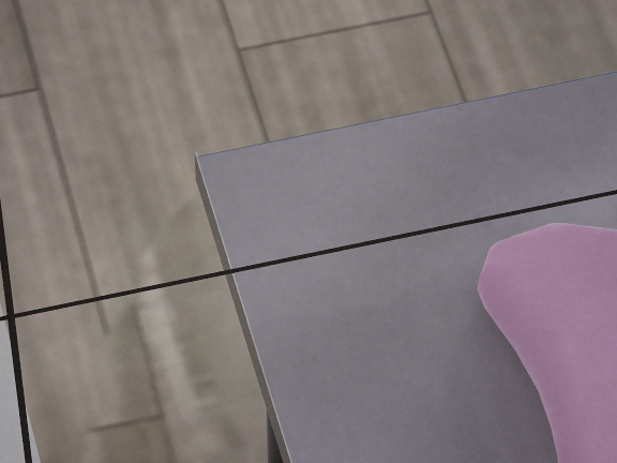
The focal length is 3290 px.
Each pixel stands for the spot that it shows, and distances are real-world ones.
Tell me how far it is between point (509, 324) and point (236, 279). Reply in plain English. Roughly 0.7 feet.
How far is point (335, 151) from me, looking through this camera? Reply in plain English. About 7.7 feet from the camera.
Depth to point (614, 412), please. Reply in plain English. Somewhere near 6.8 feet.
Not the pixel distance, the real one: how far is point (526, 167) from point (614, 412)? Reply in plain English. Just about 1.0 feet.
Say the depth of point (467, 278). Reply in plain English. 7.5 feet or so.
